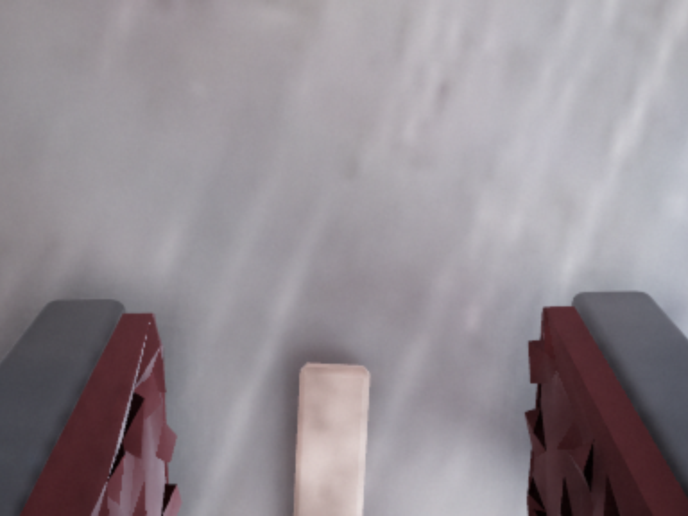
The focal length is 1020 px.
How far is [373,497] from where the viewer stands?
7.9cm

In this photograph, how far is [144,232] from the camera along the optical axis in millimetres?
76

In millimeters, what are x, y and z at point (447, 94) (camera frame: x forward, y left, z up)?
(75, -8, 12)

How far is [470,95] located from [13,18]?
0.034 m

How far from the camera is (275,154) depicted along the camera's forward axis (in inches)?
2.97

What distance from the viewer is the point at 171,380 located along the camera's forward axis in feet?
0.255

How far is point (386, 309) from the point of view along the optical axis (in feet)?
0.253

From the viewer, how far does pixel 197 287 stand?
0.077 metres

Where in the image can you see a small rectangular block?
(341, 491)

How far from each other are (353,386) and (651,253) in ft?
0.080

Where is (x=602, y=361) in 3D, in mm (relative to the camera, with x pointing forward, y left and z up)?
(60, -15, -6)

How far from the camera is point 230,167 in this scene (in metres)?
0.076

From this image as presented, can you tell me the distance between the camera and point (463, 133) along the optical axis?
0.075m
